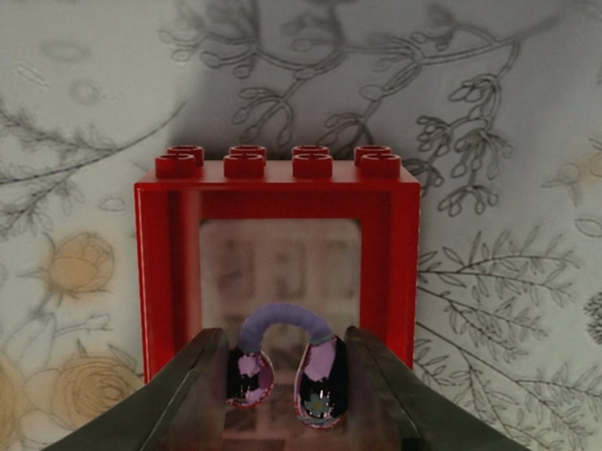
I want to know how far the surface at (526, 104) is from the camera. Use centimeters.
18.5 centimeters

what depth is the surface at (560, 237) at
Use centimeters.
19.4 centimeters

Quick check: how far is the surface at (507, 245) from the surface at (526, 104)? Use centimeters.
3.9 centimeters

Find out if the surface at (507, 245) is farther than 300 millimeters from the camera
No

